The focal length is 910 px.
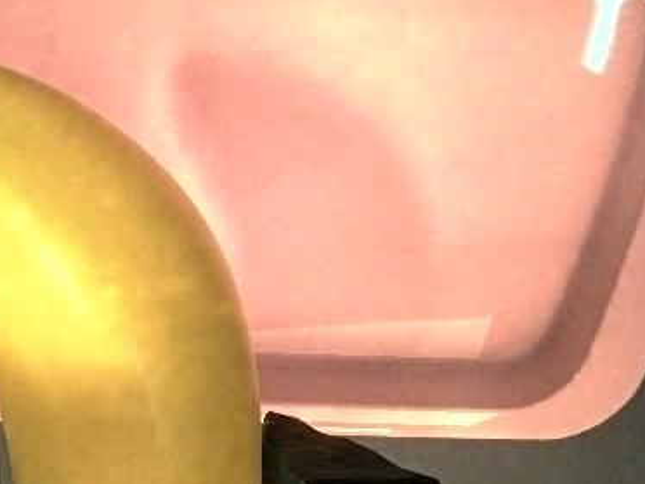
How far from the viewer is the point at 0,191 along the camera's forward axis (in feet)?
0.268

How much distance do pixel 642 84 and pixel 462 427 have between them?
0.067 meters

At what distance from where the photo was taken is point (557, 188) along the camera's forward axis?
0.164 m

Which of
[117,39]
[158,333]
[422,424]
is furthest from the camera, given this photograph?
[422,424]

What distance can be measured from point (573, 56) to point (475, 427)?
67mm

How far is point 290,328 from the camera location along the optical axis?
16.9 cm

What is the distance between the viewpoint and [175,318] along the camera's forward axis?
8.6 cm

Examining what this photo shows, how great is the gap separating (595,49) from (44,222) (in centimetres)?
10.6

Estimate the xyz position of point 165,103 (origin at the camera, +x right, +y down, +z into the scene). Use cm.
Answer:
(-2.6, -2.3, 15.0)

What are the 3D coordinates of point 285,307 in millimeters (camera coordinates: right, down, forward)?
(-7, 12, 167)

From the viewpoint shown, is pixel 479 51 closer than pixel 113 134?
No

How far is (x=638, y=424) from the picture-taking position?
1.060 feet

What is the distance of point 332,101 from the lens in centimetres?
15.3

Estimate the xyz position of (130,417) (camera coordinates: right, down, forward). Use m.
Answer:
(-0.018, 0.017, 0.084)

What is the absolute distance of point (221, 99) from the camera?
15.1 cm

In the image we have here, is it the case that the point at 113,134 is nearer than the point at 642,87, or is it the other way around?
the point at 113,134

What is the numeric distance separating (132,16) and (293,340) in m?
0.065

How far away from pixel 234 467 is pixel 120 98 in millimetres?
77

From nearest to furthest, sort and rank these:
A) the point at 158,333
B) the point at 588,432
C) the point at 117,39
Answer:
the point at 158,333 → the point at 117,39 → the point at 588,432

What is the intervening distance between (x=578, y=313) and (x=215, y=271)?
96mm

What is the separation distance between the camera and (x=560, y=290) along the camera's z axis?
6.79 inches

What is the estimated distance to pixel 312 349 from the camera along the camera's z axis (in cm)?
17.1
